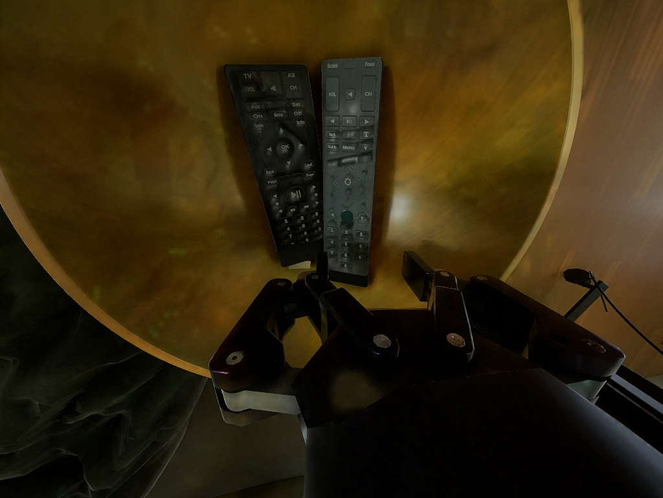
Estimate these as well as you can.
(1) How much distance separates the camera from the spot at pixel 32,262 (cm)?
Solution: Roughly 13.9 centimeters
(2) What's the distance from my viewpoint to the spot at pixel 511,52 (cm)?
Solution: Roughly 12.2 centimeters
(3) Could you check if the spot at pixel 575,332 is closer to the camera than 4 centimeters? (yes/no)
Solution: No
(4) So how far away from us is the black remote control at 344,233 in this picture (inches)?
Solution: Roughly 7.9 inches
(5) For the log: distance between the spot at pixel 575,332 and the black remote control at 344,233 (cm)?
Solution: Roughly 15.1 centimeters
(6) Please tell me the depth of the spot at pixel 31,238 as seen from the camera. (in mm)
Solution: Roughly 93 millimeters
